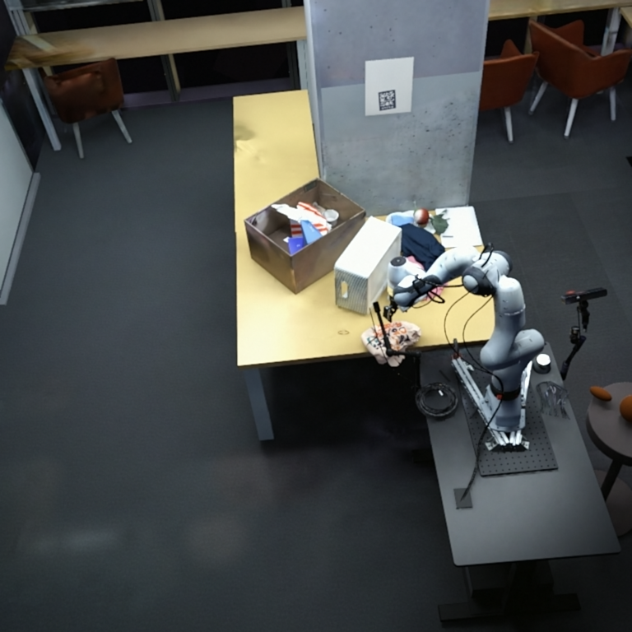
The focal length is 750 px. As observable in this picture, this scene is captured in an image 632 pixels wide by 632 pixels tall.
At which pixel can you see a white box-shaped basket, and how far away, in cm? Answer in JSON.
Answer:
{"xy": [362, 279], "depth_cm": 337.6}

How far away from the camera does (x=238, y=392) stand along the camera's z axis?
4.226 meters

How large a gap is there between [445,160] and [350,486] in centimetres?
171.1

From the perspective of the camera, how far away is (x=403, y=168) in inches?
149.65

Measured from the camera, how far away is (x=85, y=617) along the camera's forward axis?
11.300 feet

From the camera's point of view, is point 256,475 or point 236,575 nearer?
point 236,575

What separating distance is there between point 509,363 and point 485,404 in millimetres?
337

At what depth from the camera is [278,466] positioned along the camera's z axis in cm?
389.7

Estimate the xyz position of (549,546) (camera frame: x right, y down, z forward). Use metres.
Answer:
(0.850, 0.841, 2.743)

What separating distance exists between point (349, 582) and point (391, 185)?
195.5 centimetres

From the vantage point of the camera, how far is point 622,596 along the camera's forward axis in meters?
3.340

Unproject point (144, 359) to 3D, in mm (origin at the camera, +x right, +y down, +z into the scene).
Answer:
(-1010, 254, 4436)

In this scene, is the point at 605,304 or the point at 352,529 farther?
the point at 605,304

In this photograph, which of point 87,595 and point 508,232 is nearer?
point 87,595

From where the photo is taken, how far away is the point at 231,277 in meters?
4.835

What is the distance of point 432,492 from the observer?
3.738 metres

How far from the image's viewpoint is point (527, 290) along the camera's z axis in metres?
4.582

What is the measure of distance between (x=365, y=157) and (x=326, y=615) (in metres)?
2.168
